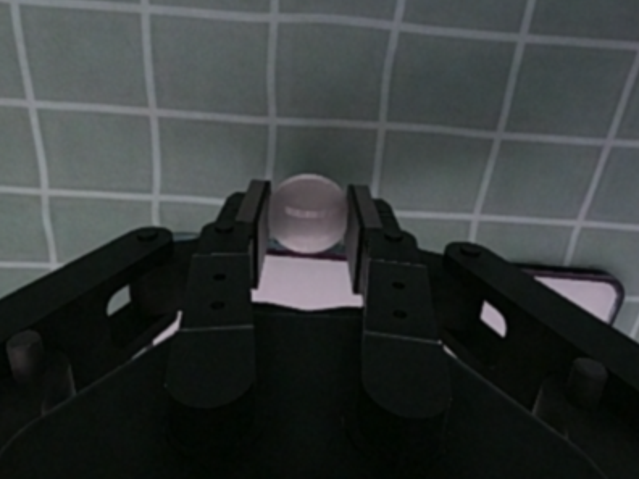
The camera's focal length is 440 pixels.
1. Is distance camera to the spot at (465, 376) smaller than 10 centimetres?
yes
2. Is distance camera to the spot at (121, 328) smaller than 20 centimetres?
yes
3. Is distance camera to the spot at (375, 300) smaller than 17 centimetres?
yes
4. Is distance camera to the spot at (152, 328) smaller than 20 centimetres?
yes
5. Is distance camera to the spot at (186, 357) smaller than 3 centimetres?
no
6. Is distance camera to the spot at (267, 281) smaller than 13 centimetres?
no
